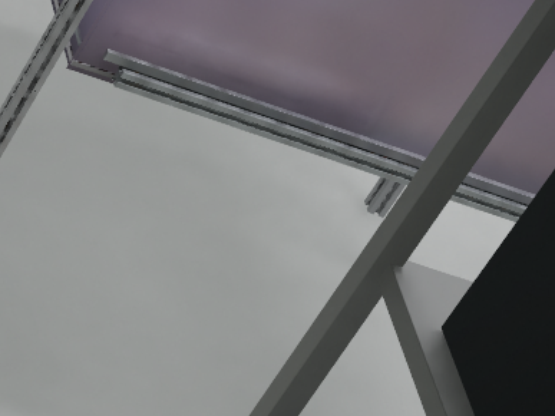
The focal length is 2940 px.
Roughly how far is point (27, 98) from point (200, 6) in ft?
0.962

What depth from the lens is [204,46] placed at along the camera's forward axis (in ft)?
14.518

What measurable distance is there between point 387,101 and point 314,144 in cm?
13.1

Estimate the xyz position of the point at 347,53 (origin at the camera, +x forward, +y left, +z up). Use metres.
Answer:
(4.492, -0.107, 0.235)

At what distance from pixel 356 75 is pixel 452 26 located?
0.164m

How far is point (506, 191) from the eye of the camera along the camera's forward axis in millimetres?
4719

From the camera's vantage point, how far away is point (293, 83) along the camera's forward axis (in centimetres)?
450.6

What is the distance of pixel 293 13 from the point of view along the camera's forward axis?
4.423 metres

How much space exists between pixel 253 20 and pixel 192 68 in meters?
0.119

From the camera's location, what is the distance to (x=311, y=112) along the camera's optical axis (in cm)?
454.8

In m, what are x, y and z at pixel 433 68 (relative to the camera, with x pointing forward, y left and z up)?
(4.545, -0.241, 0.215)

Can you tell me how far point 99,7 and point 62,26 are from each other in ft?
0.227

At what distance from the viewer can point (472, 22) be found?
450.6 centimetres

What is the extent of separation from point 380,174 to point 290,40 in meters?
0.296

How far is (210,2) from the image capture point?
14.358ft

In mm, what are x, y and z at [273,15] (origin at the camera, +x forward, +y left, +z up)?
(4416, 6, 289)

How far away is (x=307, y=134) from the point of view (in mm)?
4540

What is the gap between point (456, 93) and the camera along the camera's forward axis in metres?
4.587
